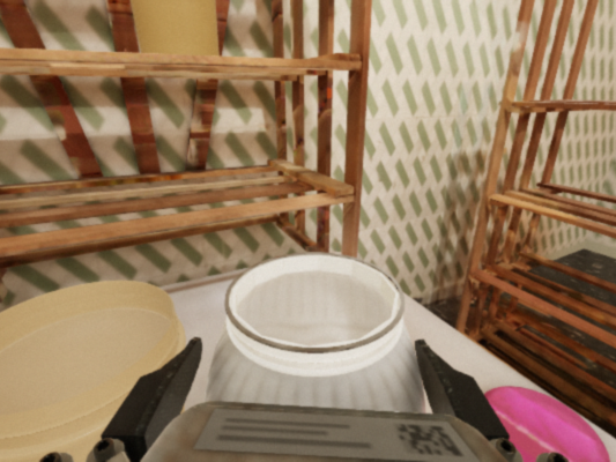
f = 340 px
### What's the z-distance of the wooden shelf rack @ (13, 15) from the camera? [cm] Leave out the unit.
51.9

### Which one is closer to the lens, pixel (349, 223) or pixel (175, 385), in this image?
pixel (175, 385)

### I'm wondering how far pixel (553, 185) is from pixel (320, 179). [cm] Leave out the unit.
78.5

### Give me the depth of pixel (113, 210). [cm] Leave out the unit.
46.5

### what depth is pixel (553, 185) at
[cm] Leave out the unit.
95.4

